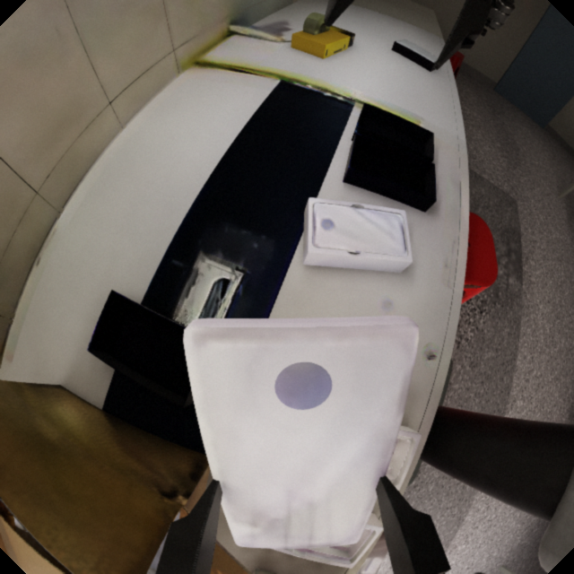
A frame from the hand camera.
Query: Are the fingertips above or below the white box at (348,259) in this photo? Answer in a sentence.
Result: The fingertips appear below the white box at (348,259) in the photo.
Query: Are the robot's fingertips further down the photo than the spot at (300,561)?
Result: No.
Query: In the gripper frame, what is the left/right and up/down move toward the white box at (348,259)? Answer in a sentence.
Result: In the wrist camera view, aligning the jaws with the white box at (348,259) takes a move of 8.6cm right and 4.5cm up.
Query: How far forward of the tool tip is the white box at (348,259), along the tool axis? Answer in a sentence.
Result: Along where the gripper points, the separation between its tips and the white box at (348,259) is 31.4cm.
